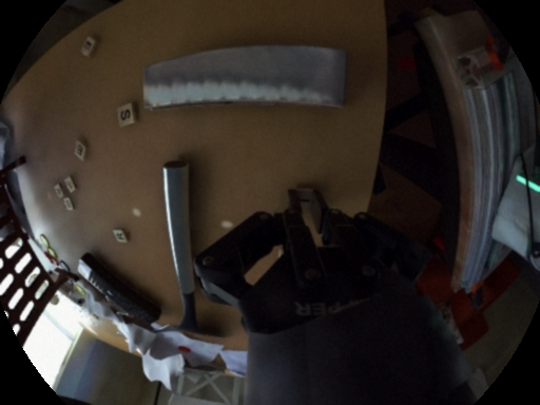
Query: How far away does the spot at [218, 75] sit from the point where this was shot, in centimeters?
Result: 8.7
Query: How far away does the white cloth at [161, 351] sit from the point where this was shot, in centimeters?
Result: 32.8
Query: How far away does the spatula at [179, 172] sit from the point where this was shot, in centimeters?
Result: 14.2
